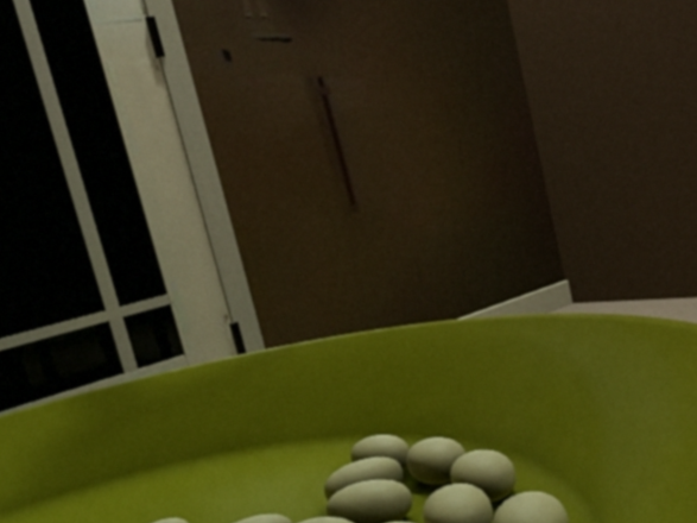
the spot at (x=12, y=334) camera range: 197 centimetres.
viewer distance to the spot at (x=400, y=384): 16 centimetres.
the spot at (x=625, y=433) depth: 10 centimetres.
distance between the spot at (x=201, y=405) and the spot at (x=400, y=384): 5 centimetres.
